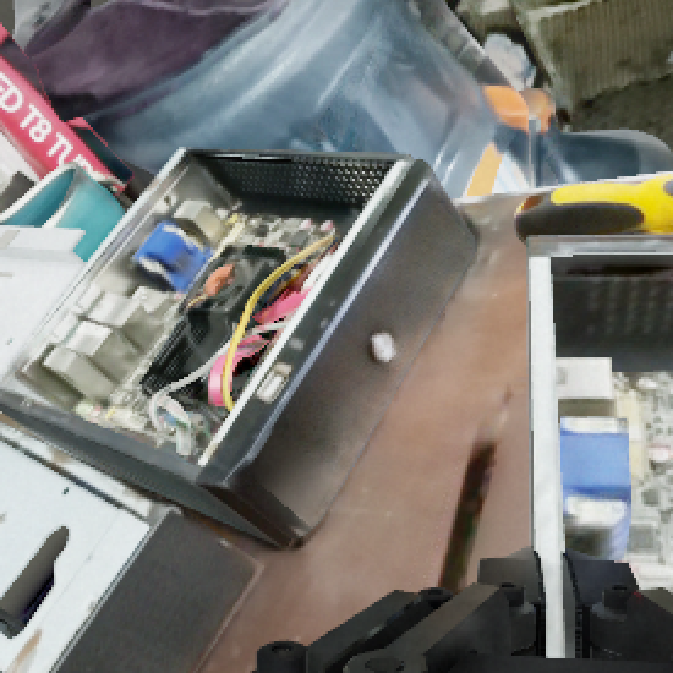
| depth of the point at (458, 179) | 29.0 inches. |
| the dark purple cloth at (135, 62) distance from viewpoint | 25.8 inches. |
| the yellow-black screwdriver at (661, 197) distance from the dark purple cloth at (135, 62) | 16.3 inches. |
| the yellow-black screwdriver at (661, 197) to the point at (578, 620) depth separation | 8.9 inches. |
